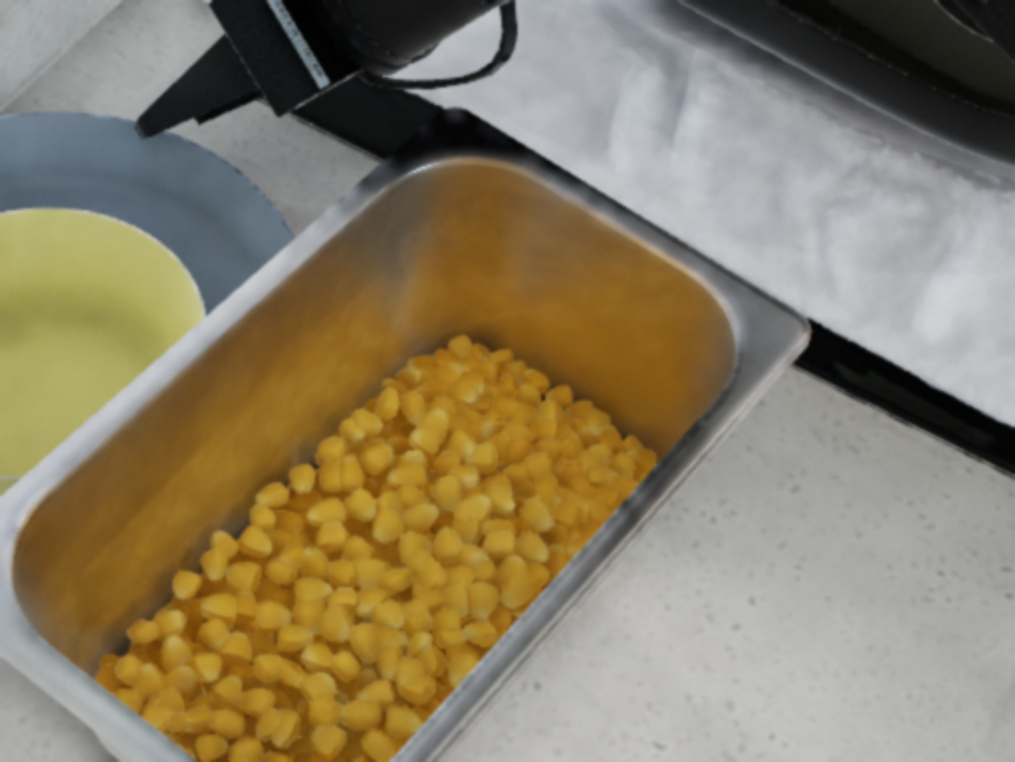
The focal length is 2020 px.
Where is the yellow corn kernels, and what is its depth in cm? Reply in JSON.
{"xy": [451, 512], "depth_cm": 72.1}
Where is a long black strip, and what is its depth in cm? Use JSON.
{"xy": [899, 391], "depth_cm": 77.9}
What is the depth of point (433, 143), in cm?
71.1
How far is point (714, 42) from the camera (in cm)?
88.4
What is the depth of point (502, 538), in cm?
70.6
